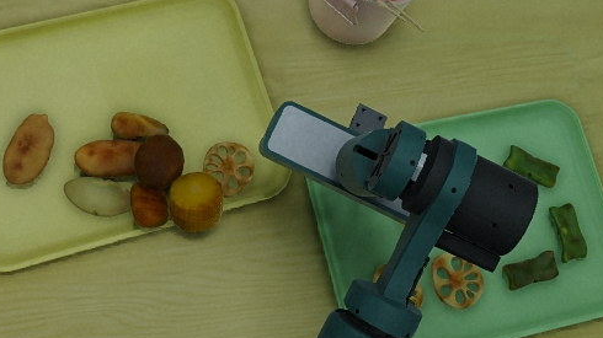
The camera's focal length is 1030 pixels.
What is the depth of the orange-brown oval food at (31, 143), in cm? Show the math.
True size ~ 7.0 cm
Edges: (12, 184), (46, 115)
Size in the image = sqrt((46 - 12)**2 + (184 - 115)**2) = 77 px
Depth = focal length * true size / size in the image = 1030 * 7.0 / 77 = 93.6 cm
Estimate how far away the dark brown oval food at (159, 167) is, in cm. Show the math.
True size ~ 5.1 cm
Edges: (159, 133), (159, 189)
Size in the image = 189 - 133 = 56 px
Depth = focal length * true size / size in the image = 1030 * 5.1 / 56 = 93.8 cm
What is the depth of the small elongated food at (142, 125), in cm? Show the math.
True size ~ 5.1 cm
Edges: (111, 125), (164, 125)
Size in the image = 164 - 111 = 53 px
Depth = focal length * true size / size in the image = 1030 * 5.1 / 53 = 99.1 cm
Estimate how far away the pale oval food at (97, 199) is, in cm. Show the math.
True size ~ 3.6 cm
Edges: (97, 177), (97, 216)
Size in the image = 216 - 177 = 39 px
Depth = focal length * true size / size in the image = 1030 * 3.6 / 39 = 95.1 cm
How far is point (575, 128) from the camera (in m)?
1.06
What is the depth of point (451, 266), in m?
0.98
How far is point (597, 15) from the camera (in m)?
1.13
